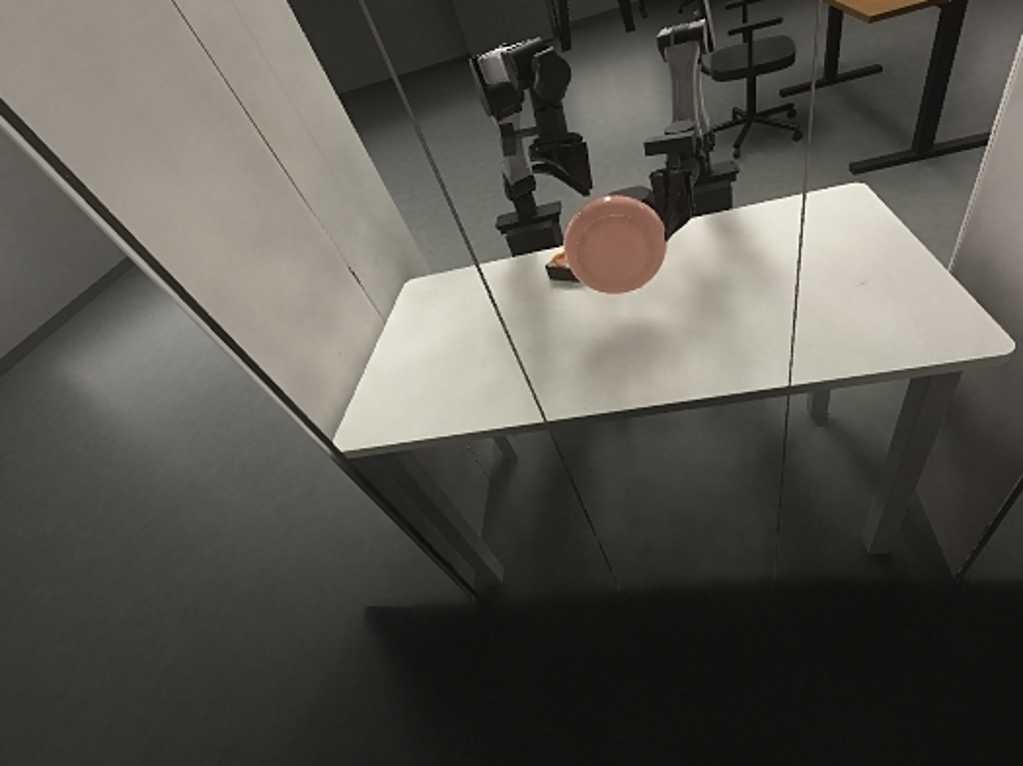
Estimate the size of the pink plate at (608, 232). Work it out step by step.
Physical size ≈ 19.0 cm
Opposite edges: (579, 280), (651, 208)
Size in pixels = sqrt((651 - 579)^2 + (280 - 208)^2) = 102 px
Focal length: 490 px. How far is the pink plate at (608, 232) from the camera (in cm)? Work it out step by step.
Distance = focal length * physical size / size in pixels = 490 * 19.0 / 102 = 91.3 cm
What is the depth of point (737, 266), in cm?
106.2
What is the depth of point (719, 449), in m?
1.618
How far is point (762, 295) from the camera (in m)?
0.976
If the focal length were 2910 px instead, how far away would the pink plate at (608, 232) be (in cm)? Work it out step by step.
Distance = focal length * physical size / size in pixels = 2910 * 19.0 / 102 = 542.1 cm
